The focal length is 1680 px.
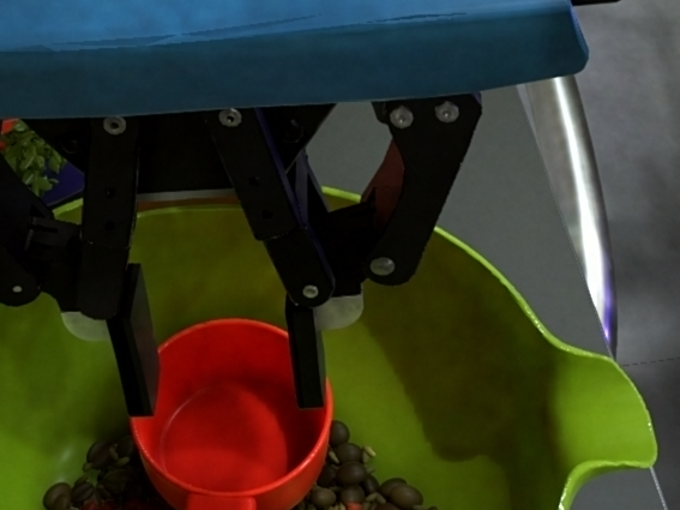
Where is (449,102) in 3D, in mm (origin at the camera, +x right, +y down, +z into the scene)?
(24, -33, 369)

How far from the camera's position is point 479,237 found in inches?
24.44

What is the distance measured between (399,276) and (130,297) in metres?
0.069

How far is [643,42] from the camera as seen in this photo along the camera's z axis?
1.985 metres

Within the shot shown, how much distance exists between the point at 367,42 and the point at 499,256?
0.364 meters

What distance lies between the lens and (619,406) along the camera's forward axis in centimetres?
47.4

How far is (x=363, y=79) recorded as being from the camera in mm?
263

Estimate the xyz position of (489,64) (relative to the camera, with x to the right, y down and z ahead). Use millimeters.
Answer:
(23, -30, 263)

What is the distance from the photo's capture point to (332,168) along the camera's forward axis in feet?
2.115

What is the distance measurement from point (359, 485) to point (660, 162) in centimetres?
137.7

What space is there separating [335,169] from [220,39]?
39.0 centimetres

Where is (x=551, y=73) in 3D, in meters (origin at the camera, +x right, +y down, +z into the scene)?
(0.034, -0.029, 0.269)

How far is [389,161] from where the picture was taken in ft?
1.323

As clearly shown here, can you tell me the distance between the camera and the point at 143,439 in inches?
20.10

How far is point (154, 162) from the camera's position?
383mm

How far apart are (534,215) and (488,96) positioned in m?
0.066

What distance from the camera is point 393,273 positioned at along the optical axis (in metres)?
0.401
